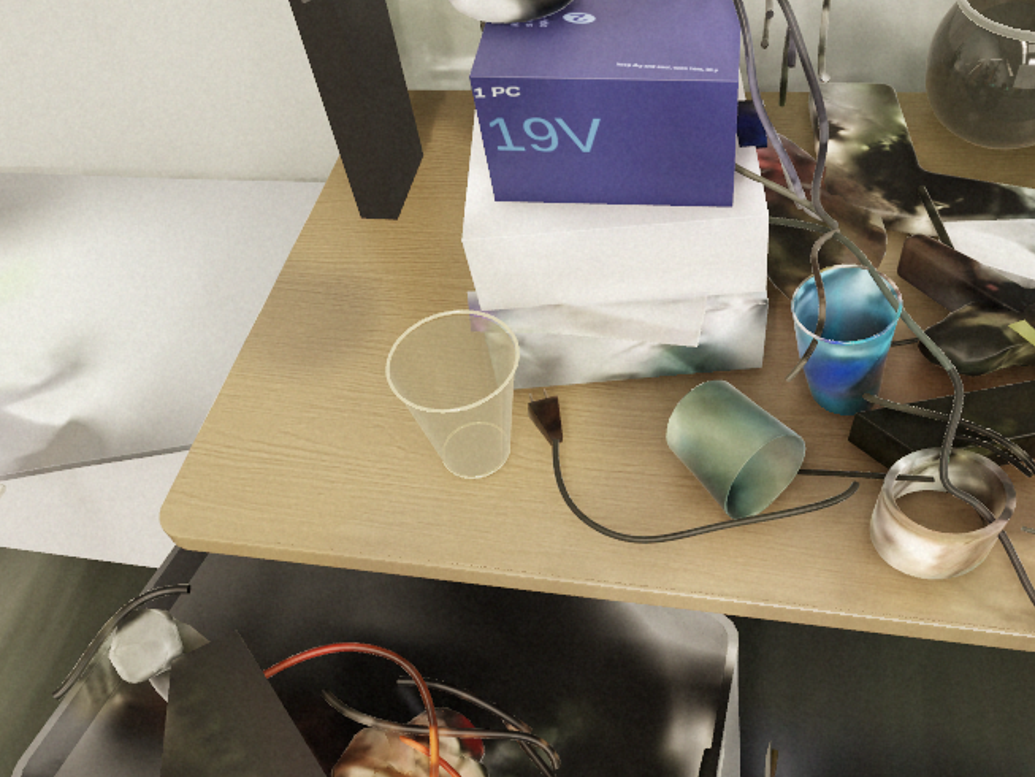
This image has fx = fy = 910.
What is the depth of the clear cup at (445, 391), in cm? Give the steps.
Real size ≈ 8.9 cm
Endpoints: (389, 386), (511, 398)
Size in the image = √((511 - 389)² + (398 - 386)²) = 123 px
Depth = focal length × real size / size in the image = 910 × 8.9 / 123 = 65.8 cm
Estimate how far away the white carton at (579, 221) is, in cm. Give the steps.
Real size ≈ 22.9 cm
Endpoints: (464, 210), (767, 240)
Size in the image = √((767 - 464)² + (240 - 210)²) = 304 px
Depth = focal length × real size / size in the image = 910 × 22.9 / 304 = 68.5 cm
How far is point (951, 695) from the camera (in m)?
1.171
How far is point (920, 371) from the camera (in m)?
0.747
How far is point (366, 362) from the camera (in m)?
0.826
